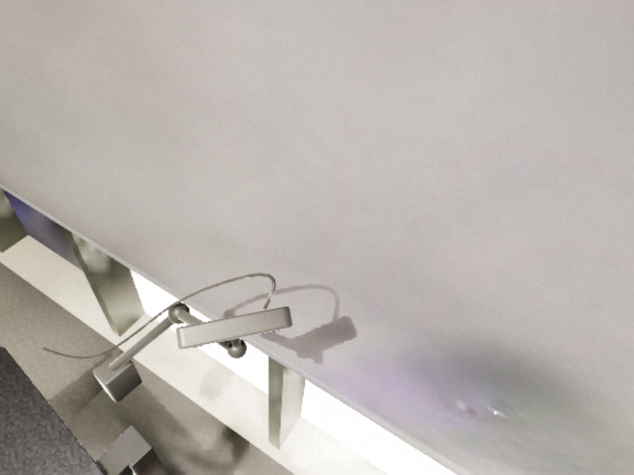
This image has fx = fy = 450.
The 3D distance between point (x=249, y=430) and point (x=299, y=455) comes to 0.25 m.
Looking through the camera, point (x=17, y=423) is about 1.00 m away.
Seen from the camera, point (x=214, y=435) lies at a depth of 2.00 m.
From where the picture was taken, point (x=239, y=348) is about 0.74 m away.
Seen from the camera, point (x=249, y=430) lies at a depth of 2.02 m.
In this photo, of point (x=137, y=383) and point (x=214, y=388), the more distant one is point (x=214, y=388).
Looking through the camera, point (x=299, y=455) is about 1.97 m away.
